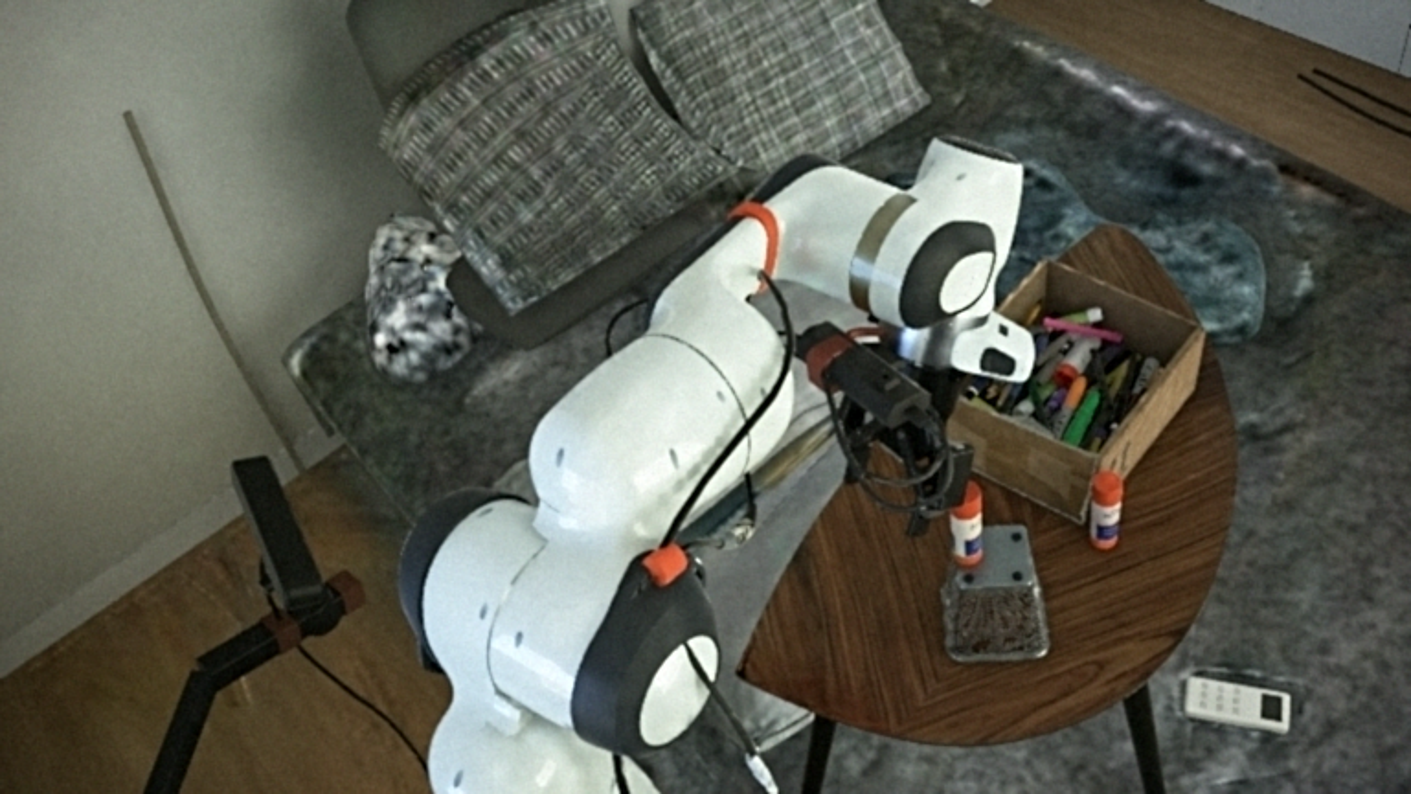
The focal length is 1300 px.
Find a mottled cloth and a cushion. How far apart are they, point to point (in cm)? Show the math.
Mottled cloth: at (412, 326), depth ~ 240.7 cm
Cushion: at (574, 147), depth ~ 229.6 cm
Gap across the image ~ 43.7 cm
Depth gap = 240.7 - 229.6 = 11.1 cm
Total distance = sqrt(gap across the image**2 + depth gap**2) = sqrt(43.7**2 + 11.1**2) = 45.1 cm
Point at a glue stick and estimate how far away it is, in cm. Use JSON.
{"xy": [959, 539], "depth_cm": 119.4}
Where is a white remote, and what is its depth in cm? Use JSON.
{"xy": [1196, 697], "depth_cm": 173.6}
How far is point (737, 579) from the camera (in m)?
1.849
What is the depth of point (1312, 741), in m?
1.690
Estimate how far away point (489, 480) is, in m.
2.241
